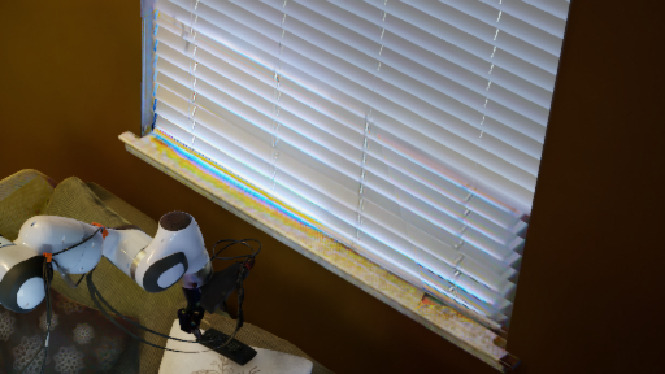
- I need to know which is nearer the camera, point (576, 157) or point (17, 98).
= point (576, 157)
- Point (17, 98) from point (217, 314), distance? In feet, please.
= 3.9
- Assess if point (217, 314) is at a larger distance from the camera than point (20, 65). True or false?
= false
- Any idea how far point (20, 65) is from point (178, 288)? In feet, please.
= 3.5
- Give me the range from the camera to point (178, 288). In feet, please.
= 12.9
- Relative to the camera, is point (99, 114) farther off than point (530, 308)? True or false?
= true
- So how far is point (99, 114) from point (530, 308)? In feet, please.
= 4.8
